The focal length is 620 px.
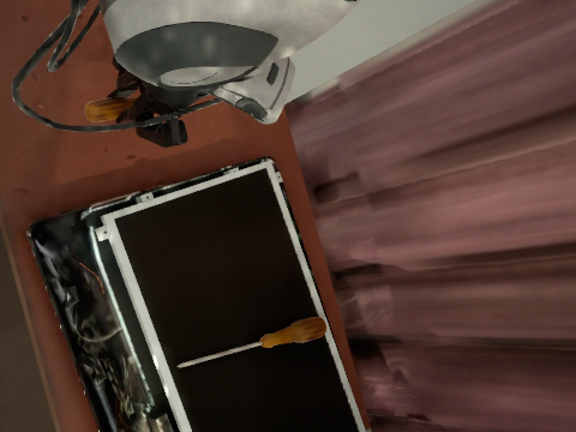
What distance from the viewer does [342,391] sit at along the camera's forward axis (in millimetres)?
871

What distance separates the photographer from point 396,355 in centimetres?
101.9

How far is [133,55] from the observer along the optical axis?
394 mm

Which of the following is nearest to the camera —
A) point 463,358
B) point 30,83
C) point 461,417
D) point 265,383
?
point 30,83

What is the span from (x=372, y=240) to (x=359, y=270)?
0.089 meters

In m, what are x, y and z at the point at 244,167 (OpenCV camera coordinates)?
(-0.060, -0.067, 0.854)

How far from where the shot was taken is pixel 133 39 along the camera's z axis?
1.258 feet

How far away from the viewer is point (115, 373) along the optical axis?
70.5 centimetres

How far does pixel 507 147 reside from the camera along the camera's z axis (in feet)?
2.567

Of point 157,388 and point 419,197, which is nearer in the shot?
point 157,388

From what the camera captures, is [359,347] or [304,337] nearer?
[304,337]

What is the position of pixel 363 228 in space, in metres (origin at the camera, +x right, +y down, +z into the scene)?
(0.119, 0.020, 0.993)

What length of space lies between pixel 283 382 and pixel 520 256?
342 millimetres

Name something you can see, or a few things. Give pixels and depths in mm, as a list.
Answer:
- yellow handled screwdriver [119,105]: 680 mm

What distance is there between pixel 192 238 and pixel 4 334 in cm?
53.4

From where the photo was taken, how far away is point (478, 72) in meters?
0.787

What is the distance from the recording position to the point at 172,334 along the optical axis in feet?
2.384

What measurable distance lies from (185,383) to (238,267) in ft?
0.521
